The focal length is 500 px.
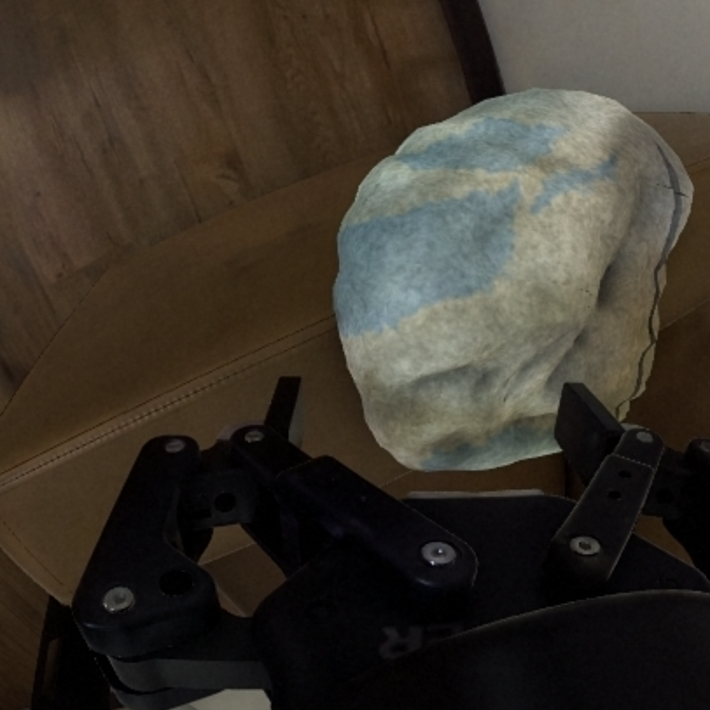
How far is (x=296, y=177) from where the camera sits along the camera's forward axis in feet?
2.850

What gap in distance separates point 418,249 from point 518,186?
0.044 metres

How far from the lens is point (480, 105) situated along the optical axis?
0.666ft

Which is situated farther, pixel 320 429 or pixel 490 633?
pixel 320 429

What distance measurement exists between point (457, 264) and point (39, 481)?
21.7cm

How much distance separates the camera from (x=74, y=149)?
72.9 cm

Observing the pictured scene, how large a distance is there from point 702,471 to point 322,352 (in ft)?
0.544

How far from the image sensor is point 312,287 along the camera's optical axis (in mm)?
274

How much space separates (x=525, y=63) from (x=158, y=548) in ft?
2.842

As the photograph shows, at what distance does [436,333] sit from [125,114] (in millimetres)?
810

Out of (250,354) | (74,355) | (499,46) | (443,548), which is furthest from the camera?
(499,46)

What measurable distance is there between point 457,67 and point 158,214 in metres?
0.633

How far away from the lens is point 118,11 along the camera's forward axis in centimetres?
65.9

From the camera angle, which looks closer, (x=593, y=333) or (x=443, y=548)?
(x=443, y=548)

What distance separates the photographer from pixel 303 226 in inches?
16.67

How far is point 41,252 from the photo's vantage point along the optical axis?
0.772m

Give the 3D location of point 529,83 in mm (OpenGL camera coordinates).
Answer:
(286, 454, -722)

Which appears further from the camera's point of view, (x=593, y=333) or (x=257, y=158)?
(x=257, y=158)

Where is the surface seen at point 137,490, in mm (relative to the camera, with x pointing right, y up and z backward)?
(-44, -27, -93)

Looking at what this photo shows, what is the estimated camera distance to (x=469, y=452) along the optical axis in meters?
0.202

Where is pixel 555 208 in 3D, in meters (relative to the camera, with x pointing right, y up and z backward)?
(0.072, 0.053, -0.167)

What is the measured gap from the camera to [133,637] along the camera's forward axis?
0.063 m

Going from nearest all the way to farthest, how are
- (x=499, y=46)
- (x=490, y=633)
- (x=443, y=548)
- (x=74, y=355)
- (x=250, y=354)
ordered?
(x=490, y=633)
(x=443, y=548)
(x=250, y=354)
(x=74, y=355)
(x=499, y=46)
